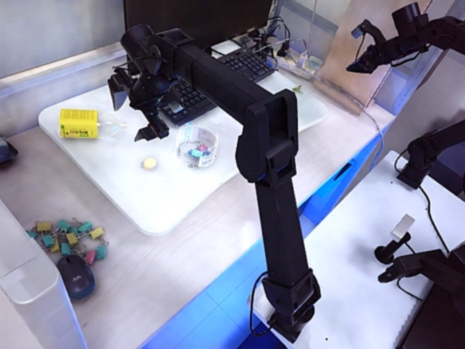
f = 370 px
check: width of the round transparent plastic container at (184,155) < 2 in?
Options: No | Yes
Answer: No
distance camera the round transparent plastic container at (184,155)
Options: 51.5 in | 34.2 in | 22.7 in
Answer: 34.2 in
